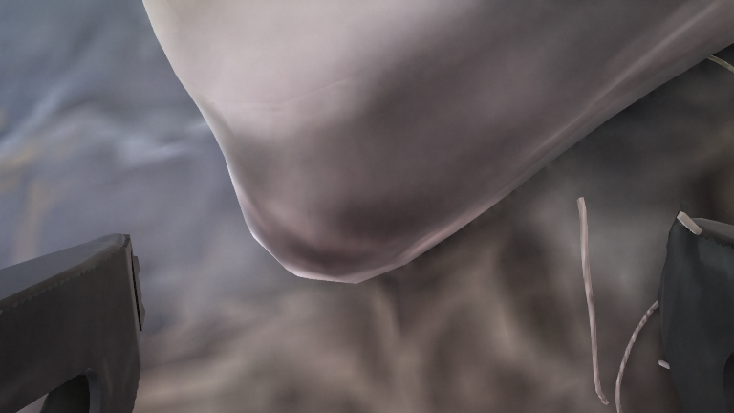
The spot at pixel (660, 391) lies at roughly 103 millimeters from the camera.
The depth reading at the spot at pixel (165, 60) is 155 millimeters.
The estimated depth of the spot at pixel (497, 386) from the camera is 112 millimeters.
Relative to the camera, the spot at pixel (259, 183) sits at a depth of 88 millimeters.
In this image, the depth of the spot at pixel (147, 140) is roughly 150 millimeters.
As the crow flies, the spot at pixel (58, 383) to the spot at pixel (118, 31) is 102 millimeters.
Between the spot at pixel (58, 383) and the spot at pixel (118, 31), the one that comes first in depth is the spot at pixel (58, 383).
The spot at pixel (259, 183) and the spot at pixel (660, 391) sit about 56 millimeters from each other.
